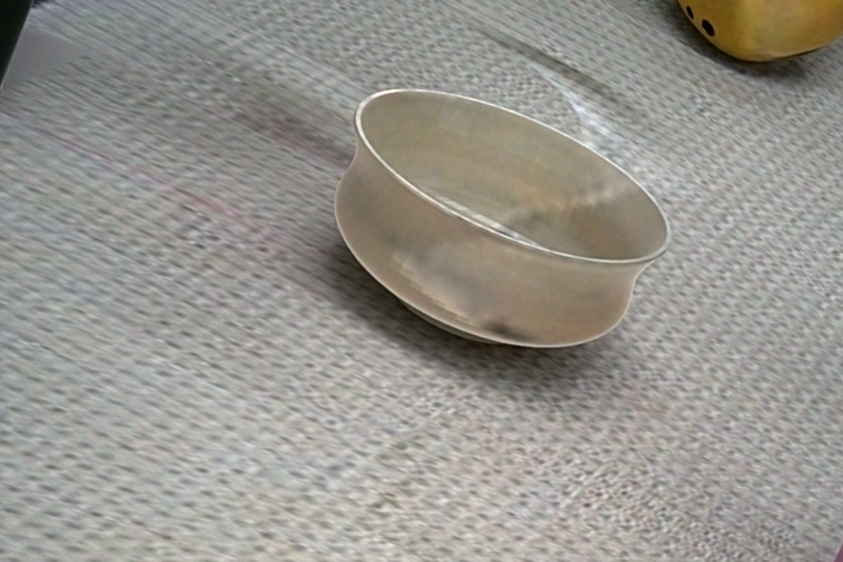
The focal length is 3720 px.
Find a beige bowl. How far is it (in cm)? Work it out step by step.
Pixel: (500, 231)
Edges: (350, 164), (633, 287)
Apparent size = √((633 − 350)² + (287 − 164)²) = 309 px
Physical size ≈ 10.6 cm
Depth = focal length × physical size / apparent size = 3720 × 10.6 / 309 = 127.6 cm
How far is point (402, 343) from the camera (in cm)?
127.6
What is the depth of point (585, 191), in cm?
134.6
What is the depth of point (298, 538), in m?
1.124
